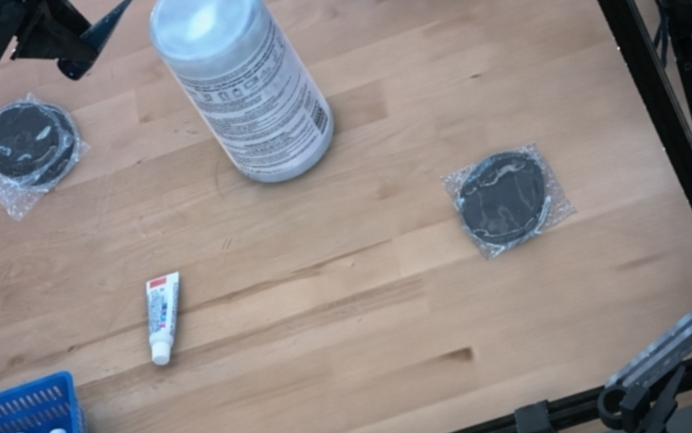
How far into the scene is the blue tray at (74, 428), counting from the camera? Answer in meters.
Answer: 2.52 metres.
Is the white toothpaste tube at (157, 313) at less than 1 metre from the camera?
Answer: No.
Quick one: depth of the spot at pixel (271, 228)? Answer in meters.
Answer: 2.64 metres.
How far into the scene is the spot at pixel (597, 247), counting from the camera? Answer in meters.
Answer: 2.50 metres.
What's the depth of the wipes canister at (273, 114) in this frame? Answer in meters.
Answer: 2.59 metres.
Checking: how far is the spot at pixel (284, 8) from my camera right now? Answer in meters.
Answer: 2.79 metres.
